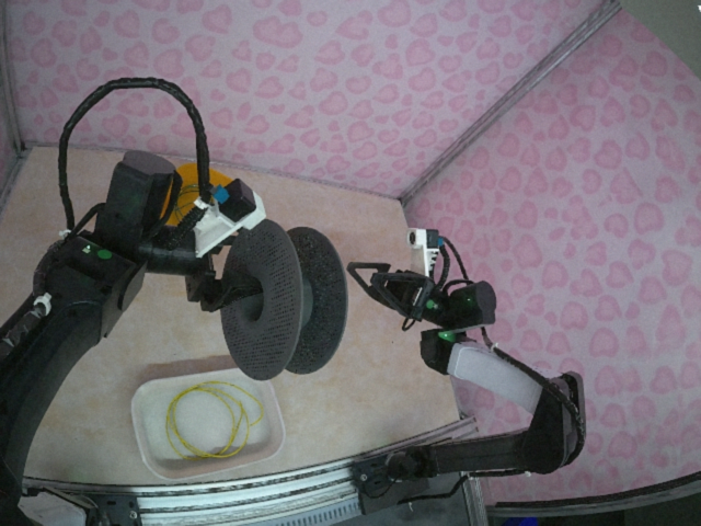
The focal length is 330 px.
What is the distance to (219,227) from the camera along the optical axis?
0.33m

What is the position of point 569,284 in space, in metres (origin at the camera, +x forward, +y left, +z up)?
(0.631, -0.501, -0.049)

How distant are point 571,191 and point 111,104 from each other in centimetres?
107.5

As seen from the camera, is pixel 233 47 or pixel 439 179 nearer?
pixel 233 47

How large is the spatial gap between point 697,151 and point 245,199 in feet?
2.69

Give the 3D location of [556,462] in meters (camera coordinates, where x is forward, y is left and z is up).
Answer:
(0.290, -0.253, -0.245)

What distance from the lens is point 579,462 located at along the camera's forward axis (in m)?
0.52

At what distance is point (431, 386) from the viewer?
30.59 inches

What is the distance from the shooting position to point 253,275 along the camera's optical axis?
386 millimetres

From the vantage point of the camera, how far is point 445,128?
841 millimetres

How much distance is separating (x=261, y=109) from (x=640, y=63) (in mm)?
912

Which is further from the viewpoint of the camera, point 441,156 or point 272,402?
point 441,156

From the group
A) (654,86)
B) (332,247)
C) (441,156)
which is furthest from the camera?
(441,156)

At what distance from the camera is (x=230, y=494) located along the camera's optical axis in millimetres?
441

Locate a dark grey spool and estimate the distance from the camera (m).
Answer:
[307, 341], 0.403 m

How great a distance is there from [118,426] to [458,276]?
90.2cm

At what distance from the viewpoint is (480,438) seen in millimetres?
435

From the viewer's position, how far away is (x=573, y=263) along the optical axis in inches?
24.59
